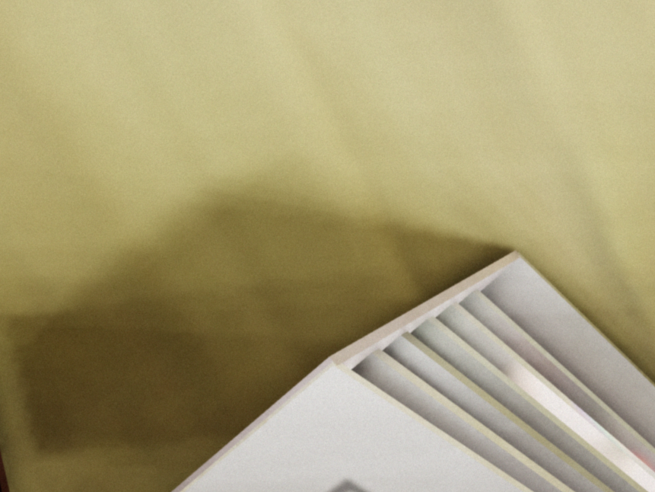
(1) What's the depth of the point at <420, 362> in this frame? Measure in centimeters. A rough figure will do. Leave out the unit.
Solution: 11
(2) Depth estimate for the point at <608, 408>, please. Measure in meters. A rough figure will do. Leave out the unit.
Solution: 0.13
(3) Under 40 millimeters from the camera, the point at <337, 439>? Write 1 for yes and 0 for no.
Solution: 0
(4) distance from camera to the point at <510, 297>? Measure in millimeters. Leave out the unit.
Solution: 127
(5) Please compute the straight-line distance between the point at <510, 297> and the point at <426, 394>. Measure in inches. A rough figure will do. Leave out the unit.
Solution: 1
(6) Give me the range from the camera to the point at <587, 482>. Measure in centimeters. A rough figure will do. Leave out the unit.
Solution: 11
